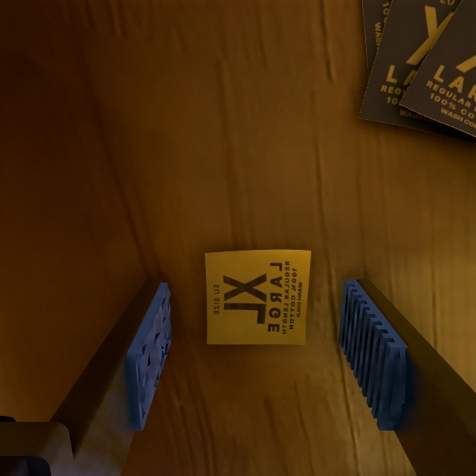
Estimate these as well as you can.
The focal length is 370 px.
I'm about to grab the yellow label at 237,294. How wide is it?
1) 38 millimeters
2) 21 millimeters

1

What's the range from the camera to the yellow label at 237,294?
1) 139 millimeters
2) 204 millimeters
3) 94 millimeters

1

